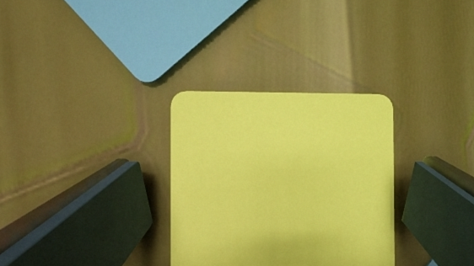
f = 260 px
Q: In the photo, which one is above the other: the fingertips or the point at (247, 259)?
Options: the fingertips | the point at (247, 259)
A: the fingertips
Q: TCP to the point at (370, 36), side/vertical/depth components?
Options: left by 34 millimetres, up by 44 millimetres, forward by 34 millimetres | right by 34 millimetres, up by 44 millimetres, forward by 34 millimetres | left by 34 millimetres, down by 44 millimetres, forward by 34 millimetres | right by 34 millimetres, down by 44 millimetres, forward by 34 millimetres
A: right by 34 millimetres, up by 44 millimetres, forward by 34 millimetres
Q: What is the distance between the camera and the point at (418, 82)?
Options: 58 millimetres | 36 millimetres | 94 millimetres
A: 94 millimetres
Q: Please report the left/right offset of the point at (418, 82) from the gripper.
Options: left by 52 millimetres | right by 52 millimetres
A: right by 52 millimetres
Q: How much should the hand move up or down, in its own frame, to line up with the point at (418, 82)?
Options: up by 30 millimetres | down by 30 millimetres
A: up by 30 millimetres
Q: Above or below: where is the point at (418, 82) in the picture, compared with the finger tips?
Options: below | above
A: above
